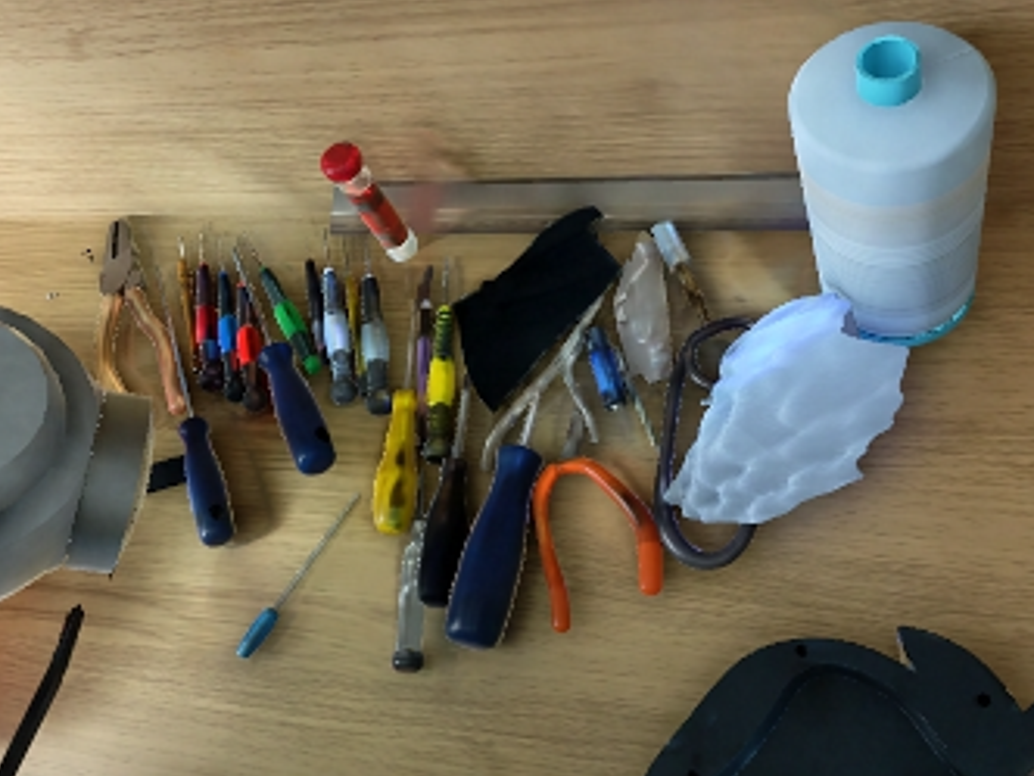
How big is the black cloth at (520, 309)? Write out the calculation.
Real size: about 10.9 cm
Endpoints: (464, 367), (597, 233)
Size in pixels = sqrt((597 - 464)^2 + (367 - 233)^2) = 189 px
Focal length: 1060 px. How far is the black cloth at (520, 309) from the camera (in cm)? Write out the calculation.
Depth = focal length * real size / size in pixels = 1060 * 10.9 / 189 = 61.1 cm
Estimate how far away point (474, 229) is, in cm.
65.9
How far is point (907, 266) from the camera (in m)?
0.475
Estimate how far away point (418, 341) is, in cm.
61.9
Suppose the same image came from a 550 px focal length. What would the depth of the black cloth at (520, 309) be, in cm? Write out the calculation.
Depth = focal length * real size / size in pixels = 550 * 10.9 / 189 = 31.7 cm
